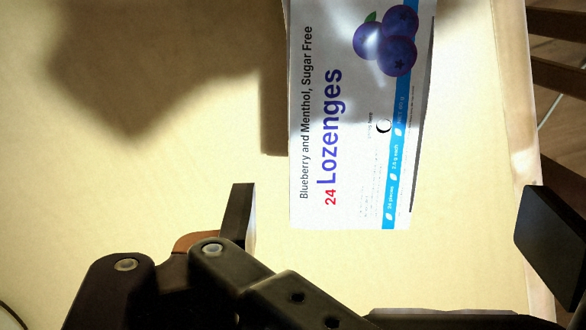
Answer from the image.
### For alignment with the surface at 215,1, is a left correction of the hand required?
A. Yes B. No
A

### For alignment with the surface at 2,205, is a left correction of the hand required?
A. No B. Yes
B

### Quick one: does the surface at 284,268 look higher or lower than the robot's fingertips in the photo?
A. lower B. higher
A

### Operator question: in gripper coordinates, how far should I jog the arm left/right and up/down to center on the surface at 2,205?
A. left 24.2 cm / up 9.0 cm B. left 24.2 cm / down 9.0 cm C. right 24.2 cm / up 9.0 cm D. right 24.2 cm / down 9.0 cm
B

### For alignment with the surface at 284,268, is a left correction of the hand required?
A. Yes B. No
A

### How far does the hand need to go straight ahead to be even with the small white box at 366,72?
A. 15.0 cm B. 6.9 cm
B

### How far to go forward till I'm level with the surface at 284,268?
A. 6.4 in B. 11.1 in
A

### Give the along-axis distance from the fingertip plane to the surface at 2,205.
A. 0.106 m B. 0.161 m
B

